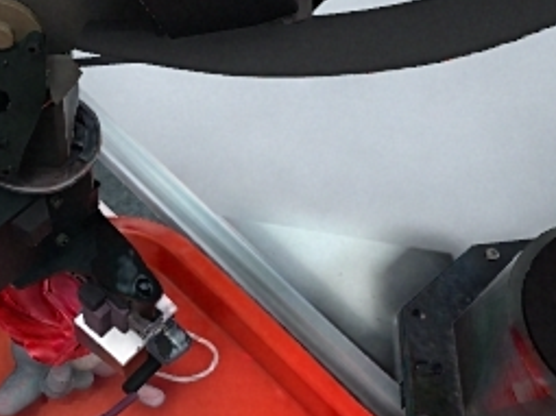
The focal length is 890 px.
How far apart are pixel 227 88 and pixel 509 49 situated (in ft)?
0.59

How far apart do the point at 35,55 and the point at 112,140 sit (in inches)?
11.14

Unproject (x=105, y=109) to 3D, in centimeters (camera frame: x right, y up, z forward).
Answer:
(-9.8, 5.6, 50.0)

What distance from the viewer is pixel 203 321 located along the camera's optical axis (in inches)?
17.58

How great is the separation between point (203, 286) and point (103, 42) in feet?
0.85

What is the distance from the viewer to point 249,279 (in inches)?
17.71

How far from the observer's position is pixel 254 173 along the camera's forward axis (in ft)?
1.61

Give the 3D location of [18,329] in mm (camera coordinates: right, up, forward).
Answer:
(-101, -48, 342)

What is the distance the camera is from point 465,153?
1.684ft

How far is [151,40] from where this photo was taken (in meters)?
0.19

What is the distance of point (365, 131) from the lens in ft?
1.68

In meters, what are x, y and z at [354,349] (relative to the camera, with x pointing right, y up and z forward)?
(0.037, -0.070, 0.437)

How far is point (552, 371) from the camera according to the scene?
1.174 ft

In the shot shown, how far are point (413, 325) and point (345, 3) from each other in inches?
9.09

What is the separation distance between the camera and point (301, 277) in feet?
1.51

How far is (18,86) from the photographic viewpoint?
213 millimetres
